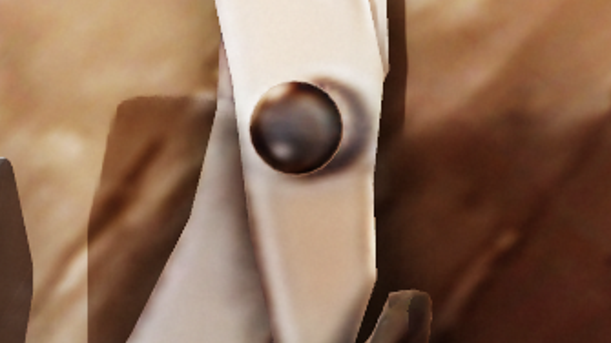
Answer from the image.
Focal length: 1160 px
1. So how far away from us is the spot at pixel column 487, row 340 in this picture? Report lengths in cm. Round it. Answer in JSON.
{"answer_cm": 12}
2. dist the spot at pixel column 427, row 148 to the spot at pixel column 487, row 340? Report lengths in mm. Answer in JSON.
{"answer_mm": 20}
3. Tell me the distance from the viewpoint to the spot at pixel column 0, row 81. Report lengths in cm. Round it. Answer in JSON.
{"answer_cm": 12}
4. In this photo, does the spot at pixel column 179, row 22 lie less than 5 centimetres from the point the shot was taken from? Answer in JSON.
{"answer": false}
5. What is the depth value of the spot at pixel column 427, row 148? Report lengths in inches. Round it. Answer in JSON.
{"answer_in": 5}
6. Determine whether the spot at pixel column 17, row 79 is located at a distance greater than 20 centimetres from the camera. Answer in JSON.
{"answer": false}
